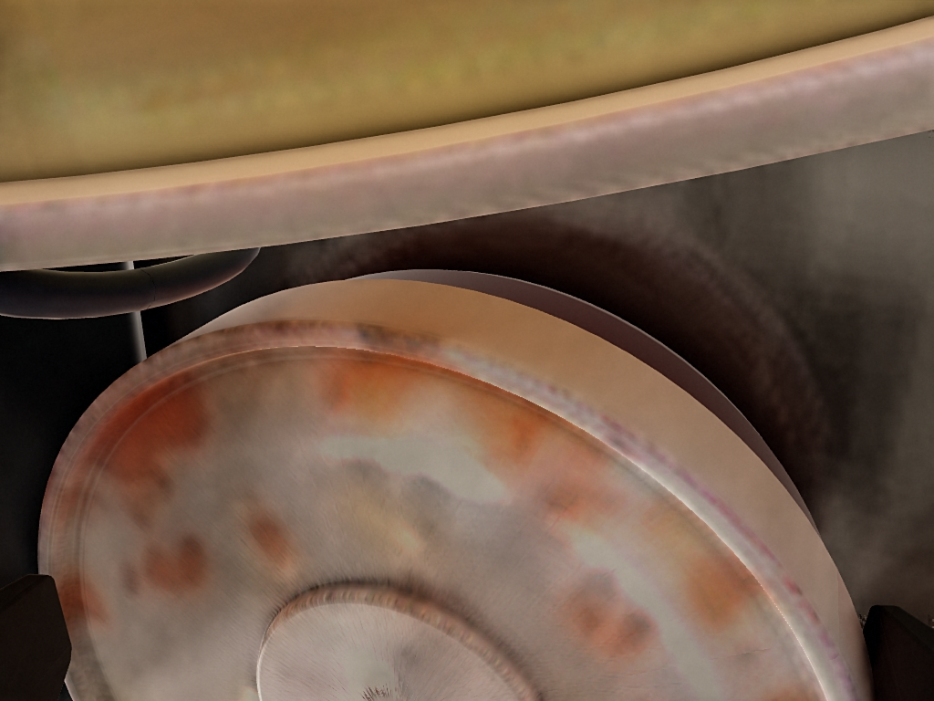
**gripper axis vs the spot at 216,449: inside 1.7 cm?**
No

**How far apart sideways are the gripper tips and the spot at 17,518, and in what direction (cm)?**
Roughly 6.6 cm left for the spot at 17,518.

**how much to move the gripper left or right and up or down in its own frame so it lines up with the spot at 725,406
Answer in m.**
Move 0.034 m right and 0.023 m up.

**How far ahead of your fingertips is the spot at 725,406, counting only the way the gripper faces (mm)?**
15 mm along the approach axis.

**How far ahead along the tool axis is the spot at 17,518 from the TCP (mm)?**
Approximately 20 mm.

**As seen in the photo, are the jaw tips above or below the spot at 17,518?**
The jaw tips appear below the spot at 17,518 in the photo.

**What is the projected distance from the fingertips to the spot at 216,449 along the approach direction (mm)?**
Roughly 14 mm.

